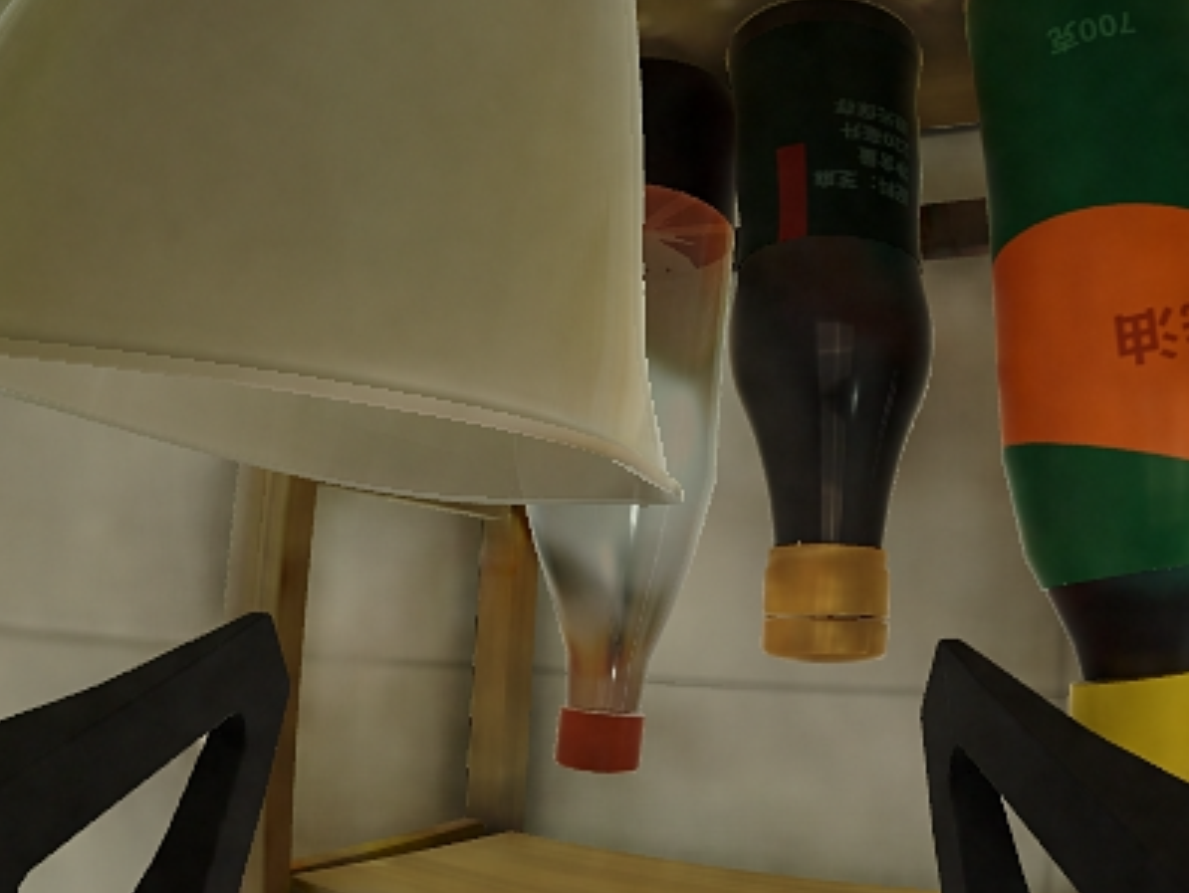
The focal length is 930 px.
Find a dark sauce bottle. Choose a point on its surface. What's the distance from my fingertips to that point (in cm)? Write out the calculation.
Where the fingertips would meet: pixel (597, 669), depth ≈ 12.1 cm
Dark sauce bottle: pixel (832, 67), depth ≈ 25.8 cm
Ahead = object depth - fingertip depth = 25.8 - 12.1 = 13.7 cm
Right of the fingertips ≈ 6.4 cm
Down from the fingertips ≈ -14.3 cm
Distance = √(ahead² + right² + down²) = √(13.7² + 6.4² + (-14.3)²) = 20.8 cm
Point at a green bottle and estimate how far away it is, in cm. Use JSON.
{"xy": [1139, 306], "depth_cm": 19.3}
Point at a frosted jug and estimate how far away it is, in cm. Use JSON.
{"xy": [348, 225], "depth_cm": 10.3}
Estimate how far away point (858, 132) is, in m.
0.254
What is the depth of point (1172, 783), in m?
0.070
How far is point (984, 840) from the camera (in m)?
0.100
